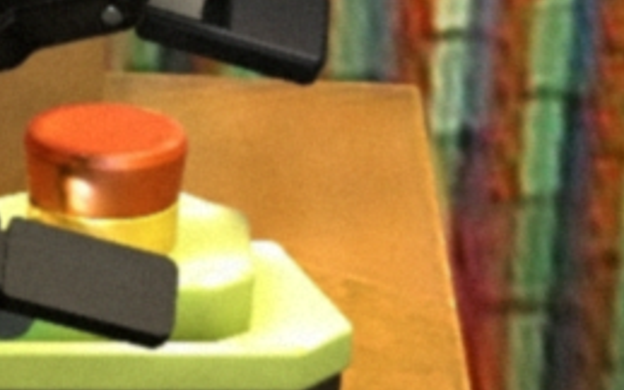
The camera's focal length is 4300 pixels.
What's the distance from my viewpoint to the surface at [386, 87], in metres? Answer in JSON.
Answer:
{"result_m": 1.43}
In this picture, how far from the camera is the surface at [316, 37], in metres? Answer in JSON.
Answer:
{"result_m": 0.84}
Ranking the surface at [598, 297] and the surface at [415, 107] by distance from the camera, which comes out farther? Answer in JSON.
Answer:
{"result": "surface at [598, 297]"}
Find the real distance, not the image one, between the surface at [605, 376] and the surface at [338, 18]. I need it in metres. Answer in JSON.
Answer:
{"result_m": 0.19}
